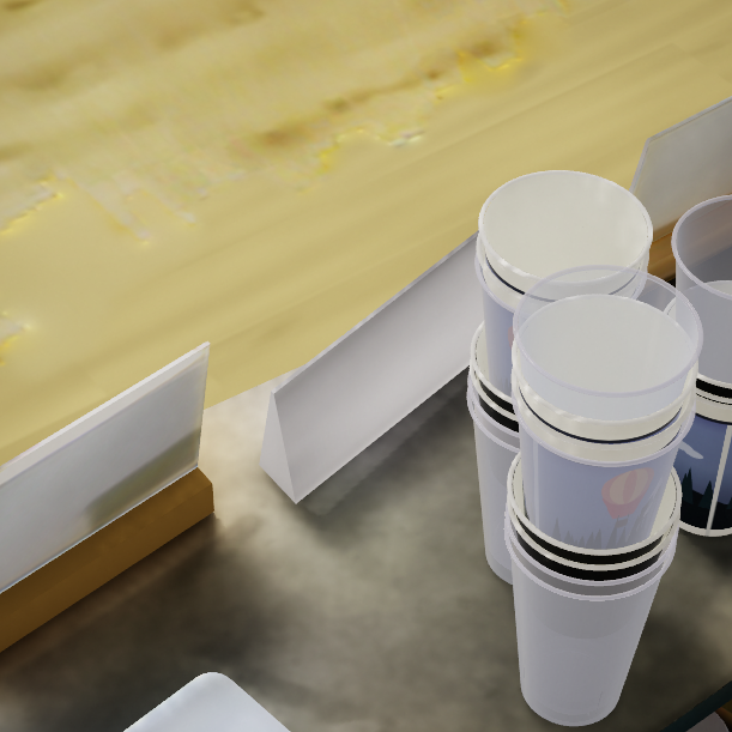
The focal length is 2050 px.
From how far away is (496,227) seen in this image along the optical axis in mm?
1100

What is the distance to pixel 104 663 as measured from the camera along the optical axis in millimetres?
1197

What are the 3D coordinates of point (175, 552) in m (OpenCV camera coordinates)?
(-0.116, 0.114, 1.257)

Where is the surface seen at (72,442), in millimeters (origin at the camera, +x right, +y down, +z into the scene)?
(-162, 42, 1133)

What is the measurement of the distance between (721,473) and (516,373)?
10.71 inches

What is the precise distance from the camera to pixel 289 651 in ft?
3.951

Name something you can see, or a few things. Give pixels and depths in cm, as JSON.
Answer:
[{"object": "white folded sign", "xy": [418, 331], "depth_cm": 132.8}]

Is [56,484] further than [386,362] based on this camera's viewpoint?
No

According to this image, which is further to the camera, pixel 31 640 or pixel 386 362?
pixel 386 362

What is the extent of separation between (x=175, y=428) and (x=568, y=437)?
0.309 meters

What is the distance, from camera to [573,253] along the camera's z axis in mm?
1132

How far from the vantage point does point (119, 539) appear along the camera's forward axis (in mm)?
1229

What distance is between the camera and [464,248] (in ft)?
4.392

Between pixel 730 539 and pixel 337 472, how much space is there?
249 millimetres

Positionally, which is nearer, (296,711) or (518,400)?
(518,400)

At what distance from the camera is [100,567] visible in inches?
48.24

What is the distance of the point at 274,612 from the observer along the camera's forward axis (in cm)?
122.4

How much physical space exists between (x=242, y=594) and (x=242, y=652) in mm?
43
